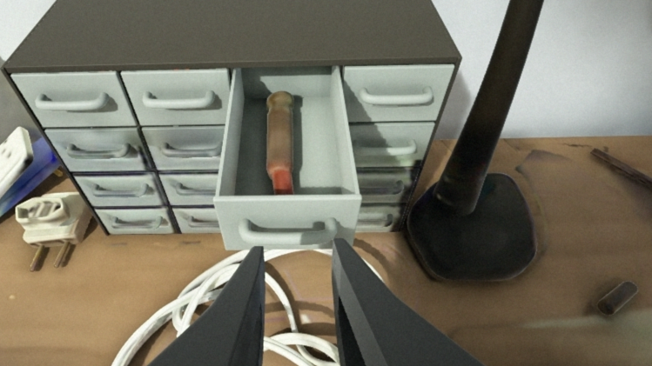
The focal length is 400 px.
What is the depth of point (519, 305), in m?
0.260
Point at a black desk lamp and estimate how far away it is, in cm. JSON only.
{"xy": [497, 228], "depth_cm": 28.0}
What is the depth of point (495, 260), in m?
0.264
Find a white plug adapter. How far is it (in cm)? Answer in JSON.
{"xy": [56, 225], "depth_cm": 28.2}
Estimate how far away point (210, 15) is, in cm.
22.3
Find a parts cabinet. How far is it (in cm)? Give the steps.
Pixel: (379, 136)
Edge pixels: (31, 118), (444, 107)
Size in pixels = sqrt((444 - 31)^2 + (118 - 107)^2) = 413 px
Real size: about 22.0 cm
Distance from the camera = focal length * real size / size in pixels = 400 * 22.0 / 413 = 21.3 cm
